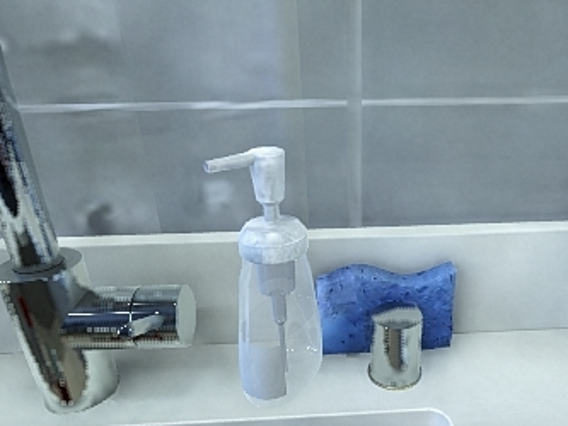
Under 60 centimetres from the camera, the metal sink fitting cap at column 393, row 372? (yes/no) Answer: yes
depth from camera for point column 251, row 213
Give it in centimetres. Roughly is fine. Spell it out. Answer: thirty-nine centimetres
How much is the distance from the soap dispenser at column 275, row 322 to point column 364, row 196? Give it in centimetres. Roughly is fine. Spell it out. Answer: thirteen centimetres
